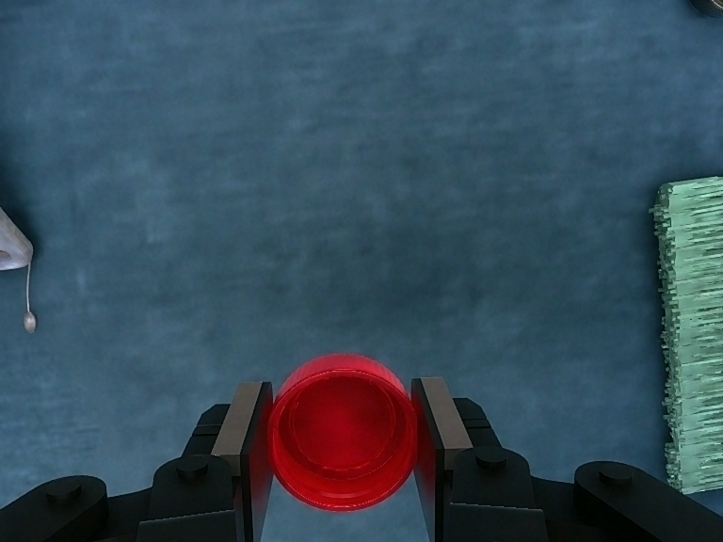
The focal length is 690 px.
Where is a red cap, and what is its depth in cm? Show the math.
Location: (362, 449)
Endpoints: (342, 353), (342, 511)
Size in pixels = 511 − 353 = 158 px
True size ≈ 3.4 cm
Depth = focal length × true size ÷ size in pixels = 690 × 3.4 ÷ 158 = 14.8 cm
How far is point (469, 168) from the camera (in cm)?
23.4
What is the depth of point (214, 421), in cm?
14.0
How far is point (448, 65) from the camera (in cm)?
22.7
